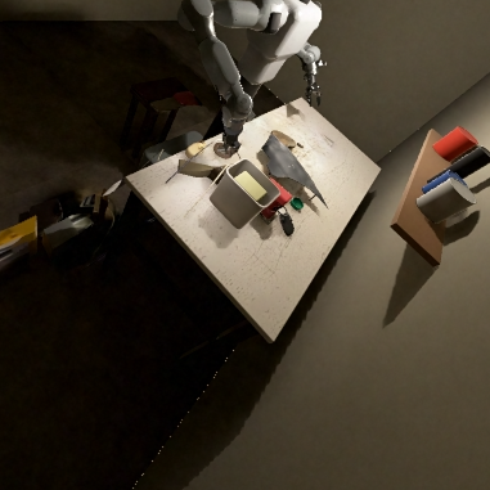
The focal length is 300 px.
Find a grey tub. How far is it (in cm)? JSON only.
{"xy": [234, 196], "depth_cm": 108.9}
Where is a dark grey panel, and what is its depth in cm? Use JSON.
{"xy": [278, 158], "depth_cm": 144.7}
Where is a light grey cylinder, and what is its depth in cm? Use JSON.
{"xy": [431, 207], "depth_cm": 94.0}
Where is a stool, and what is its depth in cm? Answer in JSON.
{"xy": [158, 94], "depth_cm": 193.0}
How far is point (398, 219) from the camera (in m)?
0.874
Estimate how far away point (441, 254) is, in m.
0.868
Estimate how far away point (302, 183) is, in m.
1.418
